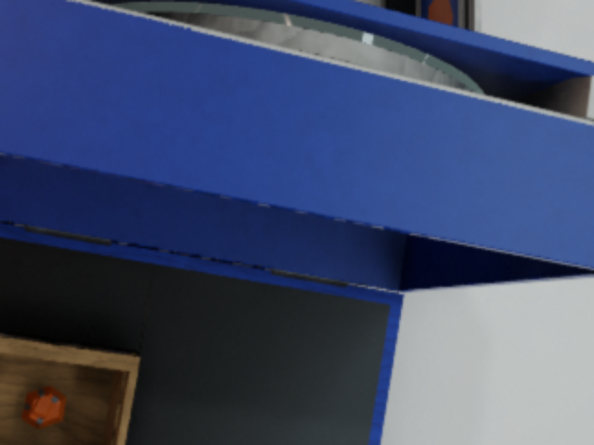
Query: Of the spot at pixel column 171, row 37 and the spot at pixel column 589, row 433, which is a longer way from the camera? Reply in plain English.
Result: Of the pair the spot at pixel column 171, row 37 and the spot at pixel column 589, row 433, the one farther out is the spot at pixel column 589, row 433.
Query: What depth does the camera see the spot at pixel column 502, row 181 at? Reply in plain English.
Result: From the viewpoint of this photo, the spot at pixel column 502, row 181 is 30.1 centimetres away.
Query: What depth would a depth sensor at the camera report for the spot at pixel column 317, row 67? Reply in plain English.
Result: Relative to the camera, the spot at pixel column 317, row 67 sits at a depth of 29.1 centimetres.
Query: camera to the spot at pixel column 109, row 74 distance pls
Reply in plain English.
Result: The z-distance from the camera to the spot at pixel column 109, row 74 is 27.8 centimetres.
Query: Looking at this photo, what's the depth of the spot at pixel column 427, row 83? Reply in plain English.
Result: In camera coordinates, the spot at pixel column 427, row 83 has a depth of 29.8 centimetres.
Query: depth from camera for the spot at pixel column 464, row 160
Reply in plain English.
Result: The picture puts the spot at pixel column 464, row 160 at a depth of 29.9 centimetres.
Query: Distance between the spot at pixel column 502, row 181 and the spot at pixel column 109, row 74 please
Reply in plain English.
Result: Between the spot at pixel column 502, row 181 and the spot at pixel column 109, row 74, the distance is 10.0 centimetres.
